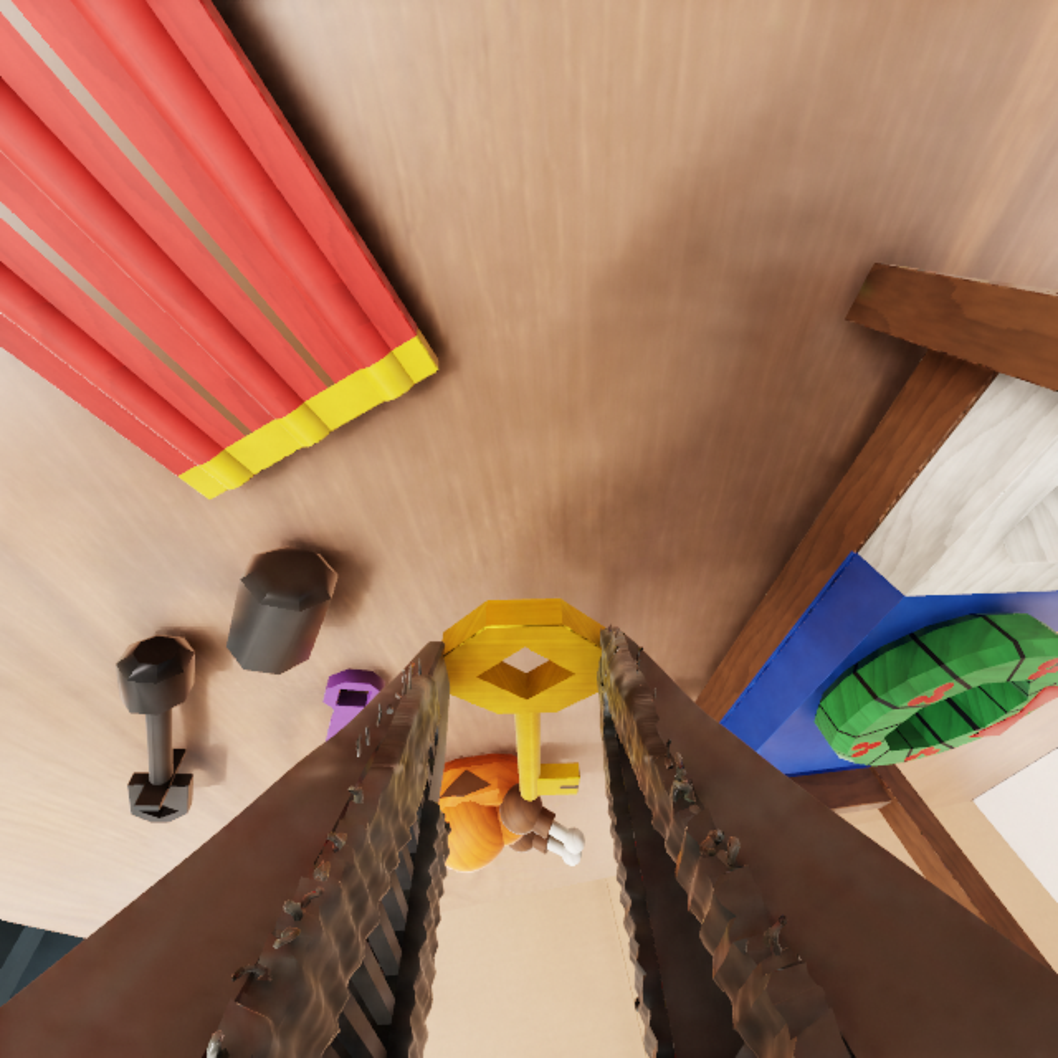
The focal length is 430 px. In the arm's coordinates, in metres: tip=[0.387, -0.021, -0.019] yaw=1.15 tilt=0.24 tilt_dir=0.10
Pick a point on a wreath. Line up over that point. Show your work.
Wreath: at (880, 716)
Spot straight below the gripper: (504, 532)
Gap right in the picture ≈ 0.094 m
Gap up in the picture ≈ -0.031 m
Picture right, in the arm's axes = (cos(yaw), sin(yaw)) = (cos(1.15), sin(1.15)) = (0.408, 0.913)
Picture up, in the arm's axes = (-sin(yaw), cos(yaw)) = (-0.913, 0.408)
Move = gap right * picture right + gap up * picture up = 0.094 * (0.408, 0.913) + (-0.031) * (-0.913, 0.408) = (0.067, 0.073) m
New position = tip + move = (0.387, -0.021) + (0.067, 0.073) = (0.454, 0.052) m
Distance to move = sqrt(0.067^2 + 0.073^2) = 0.099 m
Lined up already (within 0.02 m)? 0.099 >= 0.02, so no
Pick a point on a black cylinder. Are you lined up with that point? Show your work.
Black cylinder: at (276, 604)
Spot straight below the gripper: (504, 532)
Gap right in the picture ≈ -0.059 m
Gap up in the picture ≈ 0.003 m
Picture right, in the arm's axes = (cos(yaw), sin(yaw)) = (cos(1.15), sin(1.15)) = (0.408, 0.913)
Picture up, in the arm's axes = (-sin(yaw), cos(yaw)) = (-0.913, 0.408)
Move = gap right * picture right + gap up * picture up = -0.059 * (0.408, 0.913) + 0.003 * (-0.913, 0.408) = (-0.027, -0.053) m
New position = tip + move = (0.387, -0.021) + (-0.027, -0.053) = (0.360, -0.074) m
Distance to move = sqrt((-0.027)^2 + (-0.053)^2) = 0.059 m
Lined up (within 0.02 m)? 0.059 >= 0.02, so no
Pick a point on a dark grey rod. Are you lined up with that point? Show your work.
Dark grey rod: at (164, 660)
Spot straight below the gripper: (504, 532)
Gap right in the picture ≈ -0.105 m
Gap up in the picture ≈ -0.024 m
Picture right, in the arm's axes = (cos(yaw), sin(yaw)) = (cos(1.15), sin(1.15)) = (0.408, 0.913)
Picture up, in the arm's axes = (-sin(yaw), cos(yaw)) = (-0.913, 0.408)
Move = gap right * picture right + gap up * picture up = -0.105 * (0.408, 0.913) + (-0.024) * (-0.913, 0.408) = (-0.021, -0.106) m
New position = tip + move = (0.387, -0.021) + (-0.021, -0.106) = (0.366, -0.127) m
Distance to move = sqrt((-0.021)^2 + (-0.106)^2) = 0.108 m
Lined up (within 0.02 m)? 0.108 >= 0.02, so no
